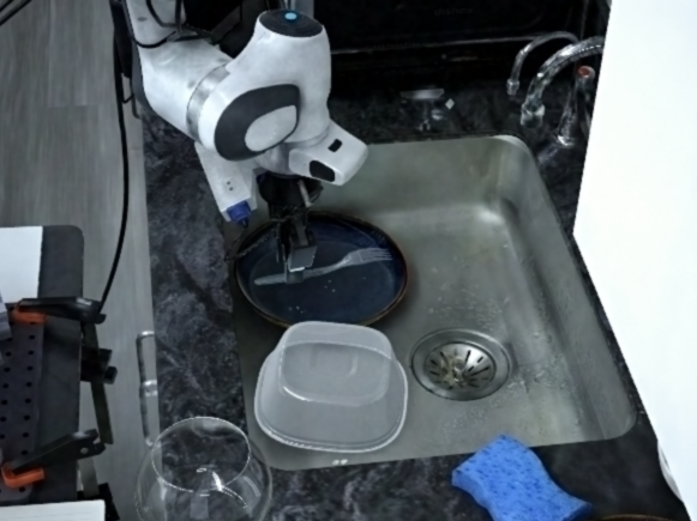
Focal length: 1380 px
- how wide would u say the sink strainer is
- 0.08 metres
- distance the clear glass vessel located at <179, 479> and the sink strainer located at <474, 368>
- 0.49 metres
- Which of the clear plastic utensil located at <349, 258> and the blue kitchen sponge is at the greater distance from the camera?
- the clear plastic utensil
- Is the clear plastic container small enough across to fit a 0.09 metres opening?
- nope
